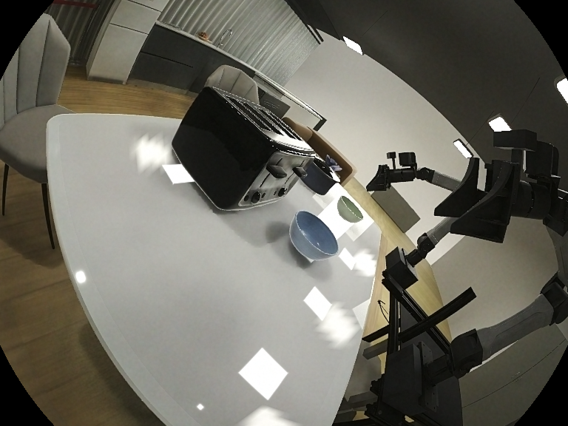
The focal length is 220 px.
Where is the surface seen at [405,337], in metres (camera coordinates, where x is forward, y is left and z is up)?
(0.577, -0.421, -0.431)

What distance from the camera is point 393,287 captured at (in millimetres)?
793

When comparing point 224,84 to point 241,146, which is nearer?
point 241,146

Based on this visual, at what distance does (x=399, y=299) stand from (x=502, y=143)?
0.805 m

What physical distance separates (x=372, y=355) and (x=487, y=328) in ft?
2.126

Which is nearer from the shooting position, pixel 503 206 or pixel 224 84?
pixel 503 206

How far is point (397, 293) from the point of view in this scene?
80.2 centimetres

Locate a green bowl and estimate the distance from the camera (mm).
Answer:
(345, 210), 792 mm

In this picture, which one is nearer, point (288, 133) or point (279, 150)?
point (279, 150)

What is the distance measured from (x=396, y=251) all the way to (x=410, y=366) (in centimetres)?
62.9

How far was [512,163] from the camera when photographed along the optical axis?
14.4cm

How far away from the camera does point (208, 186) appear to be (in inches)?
15.57

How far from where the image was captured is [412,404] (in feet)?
0.946

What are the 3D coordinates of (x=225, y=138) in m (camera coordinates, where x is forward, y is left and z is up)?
(0.363, 0.104, 0.133)

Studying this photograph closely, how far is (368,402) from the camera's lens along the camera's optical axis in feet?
1.682

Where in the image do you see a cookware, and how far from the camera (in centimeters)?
[322, 166], 80.4 centimeters

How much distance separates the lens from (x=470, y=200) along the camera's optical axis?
25.6 cm

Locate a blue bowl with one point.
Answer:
(314,231)

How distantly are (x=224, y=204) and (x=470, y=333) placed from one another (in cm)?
59.4

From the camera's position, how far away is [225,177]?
37.6 cm
